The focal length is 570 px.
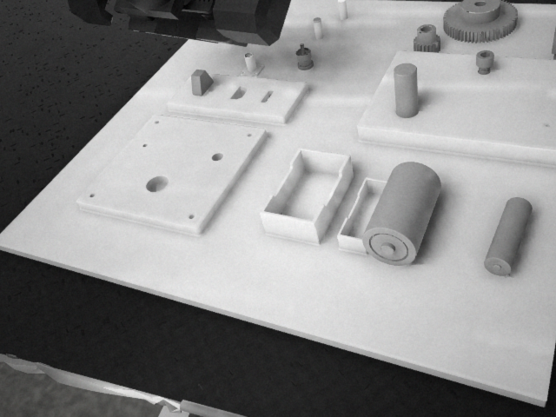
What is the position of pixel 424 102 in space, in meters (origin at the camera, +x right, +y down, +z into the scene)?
(0.109, -0.079, 0.423)

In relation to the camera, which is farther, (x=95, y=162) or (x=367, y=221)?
(x=95, y=162)

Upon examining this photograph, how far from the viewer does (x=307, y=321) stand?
12.80 inches

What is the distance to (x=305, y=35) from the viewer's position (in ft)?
1.828

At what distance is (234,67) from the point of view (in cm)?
54.1

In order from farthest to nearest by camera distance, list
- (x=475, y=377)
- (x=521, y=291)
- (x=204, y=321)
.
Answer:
(x=204, y=321)
(x=521, y=291)
(x=475, y=377)

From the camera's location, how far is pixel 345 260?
35.1 centimetres

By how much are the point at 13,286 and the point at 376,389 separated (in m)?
0.262

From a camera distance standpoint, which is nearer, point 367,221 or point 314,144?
point 367,221

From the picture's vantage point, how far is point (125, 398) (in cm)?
124.2

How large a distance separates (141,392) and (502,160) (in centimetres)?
27.4

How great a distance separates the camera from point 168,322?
35.3 cm

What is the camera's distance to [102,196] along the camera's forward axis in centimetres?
43.0

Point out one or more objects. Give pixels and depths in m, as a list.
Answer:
- large grey cylinder (393, 239): 0.323 m
- small grey cylinder (499, 266): 0.314 m
- small grey bolt (485, 62): 0.423 m
- dark grey stepped cylinder (305, 60): 0.505 m
- small grey block (200, 77): 0.493 m
- large grey gear (472, 22): 0.492 m

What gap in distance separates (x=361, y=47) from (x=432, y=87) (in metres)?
0.111

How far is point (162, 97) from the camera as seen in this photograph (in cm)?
52.7

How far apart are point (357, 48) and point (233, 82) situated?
0.119m

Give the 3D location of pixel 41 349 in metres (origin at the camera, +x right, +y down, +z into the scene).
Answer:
(-0.147, 0.088, 0.358)
